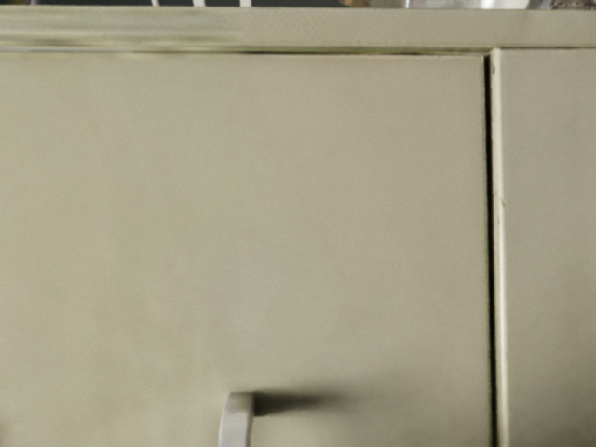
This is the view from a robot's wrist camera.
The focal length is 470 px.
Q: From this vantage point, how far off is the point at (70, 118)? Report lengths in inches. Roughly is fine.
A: 7 in
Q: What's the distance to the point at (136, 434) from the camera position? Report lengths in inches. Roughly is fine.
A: 7 in
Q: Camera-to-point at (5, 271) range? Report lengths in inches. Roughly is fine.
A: 7 in
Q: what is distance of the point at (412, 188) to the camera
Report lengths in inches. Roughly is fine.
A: 7 in
